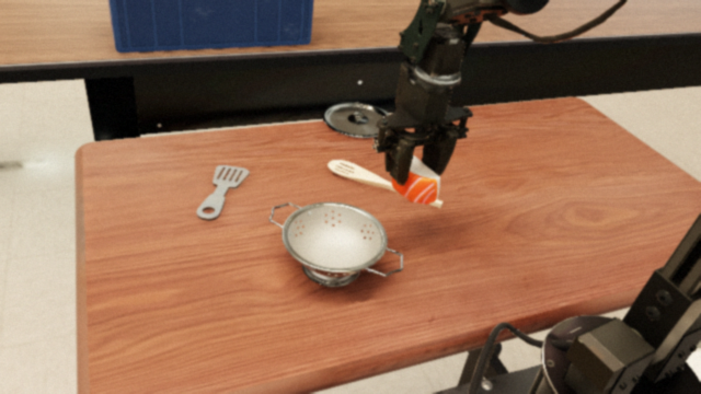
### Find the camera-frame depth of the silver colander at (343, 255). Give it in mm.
around 557 millimeters

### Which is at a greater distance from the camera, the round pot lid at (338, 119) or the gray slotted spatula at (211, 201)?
the round pot lid

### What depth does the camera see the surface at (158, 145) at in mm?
around 697 millimeters

